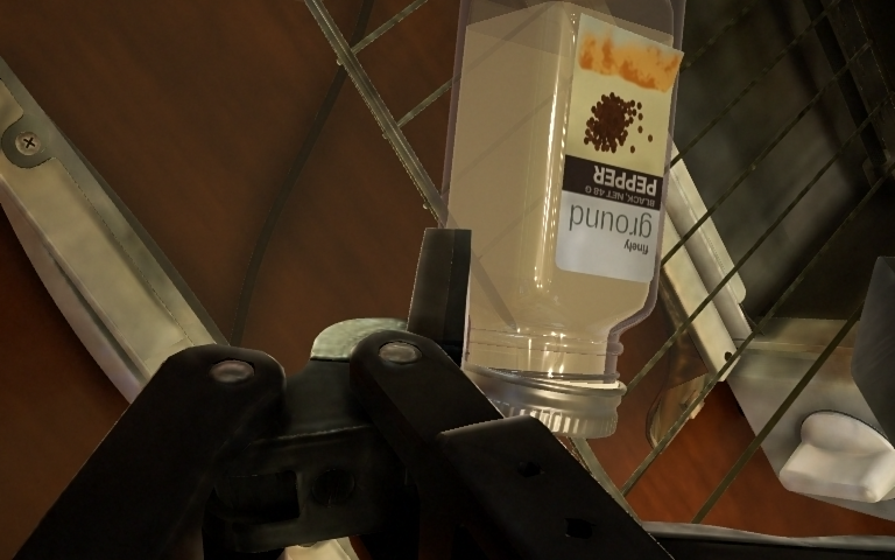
how much sideways and how much vertical for the gripper to target point 573,121
Reply in plain English. 0.008 m left and 0.004 m up.
Along the gripper's axis, how far is point 6,183 ahead of the jaws? Reply in plain English. About 0.063 m, forward only.
How far must the jaws travel forward to reach the level of point 866,53? Reply in plain English. 0.242 m from the fingertips.
Camera-to-point 573,121 range? Reply in plain English. It's about 0.238 m away.
Is point 6,183 positioned to the left or right of the gripper in this frame? Reply in plain English. The answer is left.
Point 866,53 left of the gripper? True or false? false
